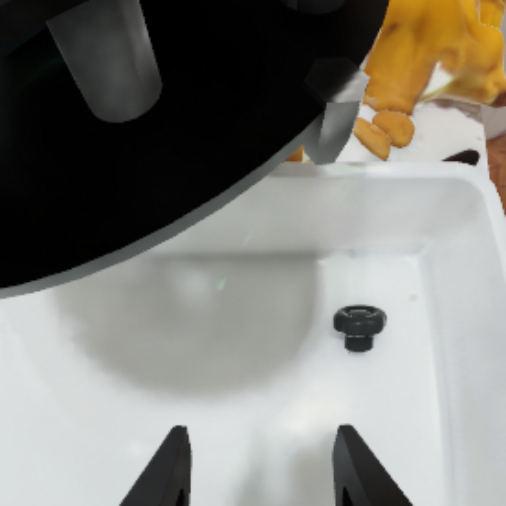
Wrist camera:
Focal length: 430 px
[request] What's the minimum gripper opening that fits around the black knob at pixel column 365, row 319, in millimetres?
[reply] approx. 32 millimetres
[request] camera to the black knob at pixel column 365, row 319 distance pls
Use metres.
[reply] approx. 0.254 metres
